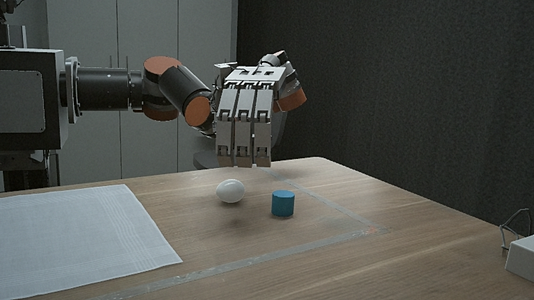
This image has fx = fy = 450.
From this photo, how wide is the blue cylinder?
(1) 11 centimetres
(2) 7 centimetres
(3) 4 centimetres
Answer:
3
